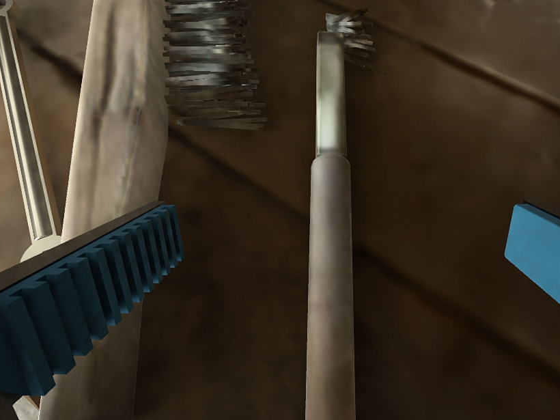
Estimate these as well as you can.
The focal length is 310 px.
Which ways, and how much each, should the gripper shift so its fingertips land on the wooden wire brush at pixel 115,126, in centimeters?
8.6 cm left, 2.6 cm up and 3.9 cm forward, gripper frame.
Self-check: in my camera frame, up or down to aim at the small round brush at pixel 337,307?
Move the hand down.
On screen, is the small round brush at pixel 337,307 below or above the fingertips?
In the 2D image, the small round brush at pixel 337,307 is below the fingertips.
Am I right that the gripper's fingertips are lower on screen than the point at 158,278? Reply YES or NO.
NO.
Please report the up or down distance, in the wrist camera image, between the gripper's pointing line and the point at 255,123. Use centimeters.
The point at 255,123 is 2.6 cm up.
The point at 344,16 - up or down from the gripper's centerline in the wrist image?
Needs to go up.
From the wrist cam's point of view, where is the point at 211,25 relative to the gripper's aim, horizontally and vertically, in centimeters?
Roughly 5.7 cm left and 6.7 cm up.
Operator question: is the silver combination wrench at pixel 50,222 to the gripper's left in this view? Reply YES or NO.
YES.
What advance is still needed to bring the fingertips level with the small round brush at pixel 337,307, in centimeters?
That'd be 0.6 cm.
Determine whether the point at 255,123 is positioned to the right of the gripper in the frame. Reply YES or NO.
NO.
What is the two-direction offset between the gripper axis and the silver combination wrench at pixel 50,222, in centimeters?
Aligning the claw with the silver combination wrench at pixel 50,222 in the end effector's frame takes 11.7 cm left and 1.2 cm down.
